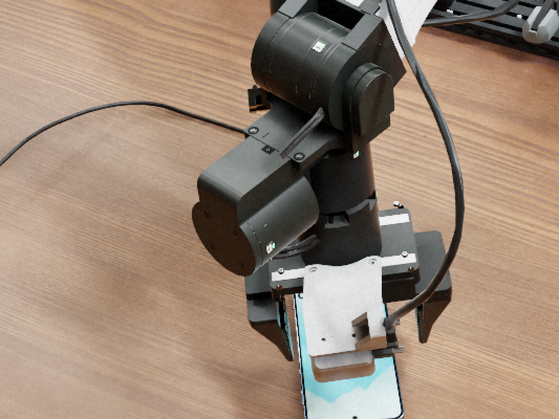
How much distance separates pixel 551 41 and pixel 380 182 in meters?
0.23

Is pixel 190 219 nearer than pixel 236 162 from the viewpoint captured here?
No

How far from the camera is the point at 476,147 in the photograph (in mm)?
1385

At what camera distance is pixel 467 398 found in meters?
1.17

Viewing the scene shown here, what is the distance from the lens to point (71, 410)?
3.878 ft

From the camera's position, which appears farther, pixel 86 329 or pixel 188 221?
pixel 188 221

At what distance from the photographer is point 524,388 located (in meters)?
1.17

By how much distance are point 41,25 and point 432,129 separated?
0.41m

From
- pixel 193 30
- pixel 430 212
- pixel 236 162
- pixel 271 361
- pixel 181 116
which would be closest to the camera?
pixel 236 162

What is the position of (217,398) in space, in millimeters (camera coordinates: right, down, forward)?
(-45, 137, 1182)

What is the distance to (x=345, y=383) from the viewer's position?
117.4 centimetres

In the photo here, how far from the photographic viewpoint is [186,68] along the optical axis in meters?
1.50

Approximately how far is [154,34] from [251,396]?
479 millimetres

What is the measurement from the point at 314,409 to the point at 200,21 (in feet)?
1.70

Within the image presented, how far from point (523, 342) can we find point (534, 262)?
0.289ft

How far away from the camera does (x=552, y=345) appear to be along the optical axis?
3.950 ft

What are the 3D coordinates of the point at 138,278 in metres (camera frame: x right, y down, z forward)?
(-0.111, 0.054, 1.285)

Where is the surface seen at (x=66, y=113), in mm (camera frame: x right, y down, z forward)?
(-190, -86, 1454)

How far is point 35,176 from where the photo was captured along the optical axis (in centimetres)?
138.9

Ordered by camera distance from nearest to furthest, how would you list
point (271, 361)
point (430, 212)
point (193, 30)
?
point (271, 361) < point (430, 212) < point (193, 30)

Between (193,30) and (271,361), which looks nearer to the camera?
(271,361)

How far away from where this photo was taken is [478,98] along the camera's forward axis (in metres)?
1.44

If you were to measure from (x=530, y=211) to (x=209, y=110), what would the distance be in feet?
1.01
